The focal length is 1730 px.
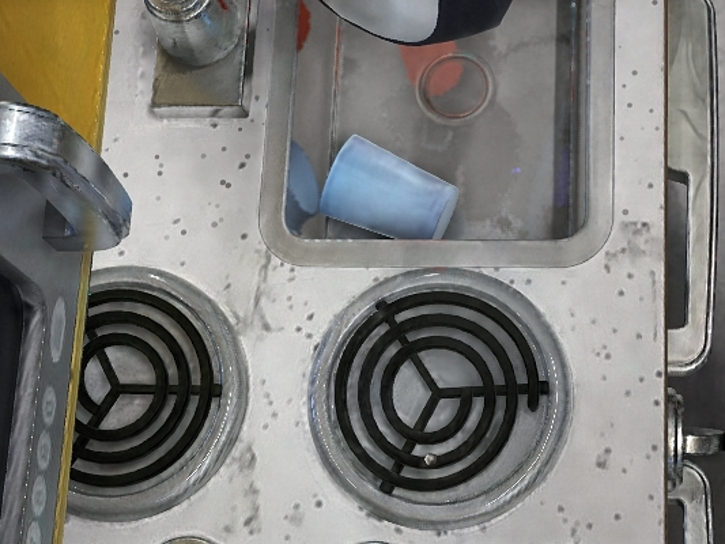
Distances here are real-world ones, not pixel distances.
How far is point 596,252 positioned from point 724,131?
2.078 feet

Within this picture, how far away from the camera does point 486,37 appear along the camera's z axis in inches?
39.42

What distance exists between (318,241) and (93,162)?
0.345 m

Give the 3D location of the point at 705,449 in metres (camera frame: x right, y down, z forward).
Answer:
(0.176, 0.091, 0.886)

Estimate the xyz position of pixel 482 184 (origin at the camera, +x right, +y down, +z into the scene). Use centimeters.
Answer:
(6.8, -5.0, 97.6)

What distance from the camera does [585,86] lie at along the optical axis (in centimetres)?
91.6

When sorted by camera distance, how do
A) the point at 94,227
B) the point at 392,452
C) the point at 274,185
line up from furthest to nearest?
the point at 274,185, the point at 392,452, the point at 94,227

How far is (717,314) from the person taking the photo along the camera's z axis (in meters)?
1.436

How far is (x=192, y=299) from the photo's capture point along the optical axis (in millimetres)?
900

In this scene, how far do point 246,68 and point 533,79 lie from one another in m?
0.171

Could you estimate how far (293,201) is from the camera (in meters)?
0.930

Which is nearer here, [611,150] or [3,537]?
[3,537]

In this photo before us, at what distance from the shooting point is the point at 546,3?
3.286 feet

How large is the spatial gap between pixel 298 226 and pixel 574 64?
0.188 m

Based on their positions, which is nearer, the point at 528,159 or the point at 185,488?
the point at 185,488

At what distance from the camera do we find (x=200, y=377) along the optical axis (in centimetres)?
88.2

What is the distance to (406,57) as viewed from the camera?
1.005m
